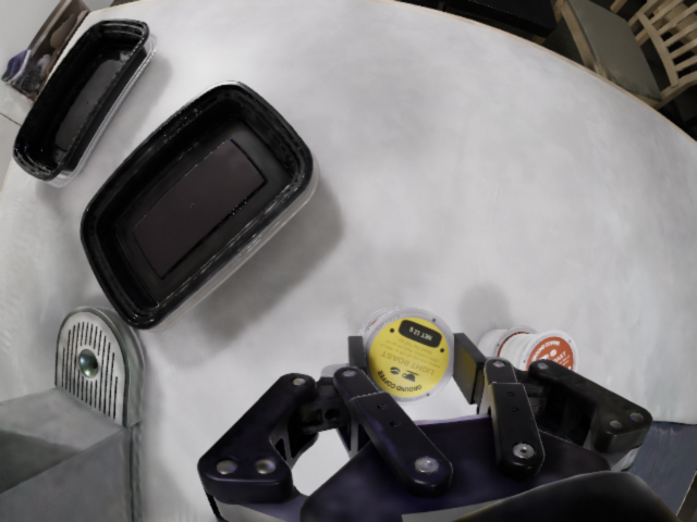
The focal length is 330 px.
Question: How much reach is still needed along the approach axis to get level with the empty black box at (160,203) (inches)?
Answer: 4.9 in

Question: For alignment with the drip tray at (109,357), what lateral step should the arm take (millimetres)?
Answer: Left: 245 mm

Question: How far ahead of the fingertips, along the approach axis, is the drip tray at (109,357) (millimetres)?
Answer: 61 mm

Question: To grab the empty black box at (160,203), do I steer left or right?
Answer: Left

